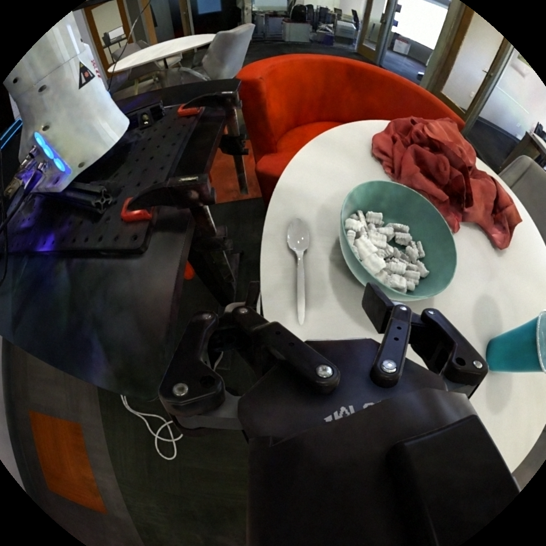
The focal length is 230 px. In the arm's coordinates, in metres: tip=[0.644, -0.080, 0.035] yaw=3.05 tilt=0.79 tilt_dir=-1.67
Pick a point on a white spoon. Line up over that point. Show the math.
White spoon: at (295, 234)
Spot straight below the gripper: (296, 315)
Offset right in the image: about 0.003 m
Offset up in the image: about 0.112 m
Image right, in the arm's axes = (cos(yaw), sin(yaw)) = (cos(3.05), sin(3.05)) = (-0.996, 0.091)
Image up, in the arm's axes = (-sin(yaw), cos(yaw)) = (-0.091, -0.996)
Move = offset right * image right + offset up * image up = 0.003 * (-0.996, 0.091) + 0.112 * (-0.091, -0.996) = (-0.013, -0.111) m
Goal = tip + move = (0.644, -0.080) + (-0.013, -0.111) = (0.631, -0.191) m
Length of the move = sqrt((-0.013)^2 + (-0.111)^2) = 0.112 m
Lined up before the move (within 0.02 m)? 0.112 >= 0.02, so no
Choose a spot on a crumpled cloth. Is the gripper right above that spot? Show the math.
Crumpled cloth: at (435, 153)
Spot straight below the gripper: (296, 315)
Offset right in the image: about 0.264 m
Offset up in the image: about 0.259 m
Image right, in the arm's axes = (cos(yaw), sin(yaw)) = (cos(3.05), sin(3.05)) = (-0.996, 0.091)
Image up, in the arm's axes = (-sin(yaw), cos(yaw)) = (-0.091, -0.996)
Move = offset right * image right + offset up * image up = 0.264 * (-0.996, 0.091) + 0.259 * (-0.091, -0.996) = (-0.287, -0.234) m
Goal = tip + move = (0.644, -0.080) + (-0.287, -0.234) = (0.357, -0.314) m
Length of the move = sqrt((-0.287)^2 + (-0.234)^2) = 0.370 m
Lined up (within 0.02 m)? 0.370 >= 0.02, so no
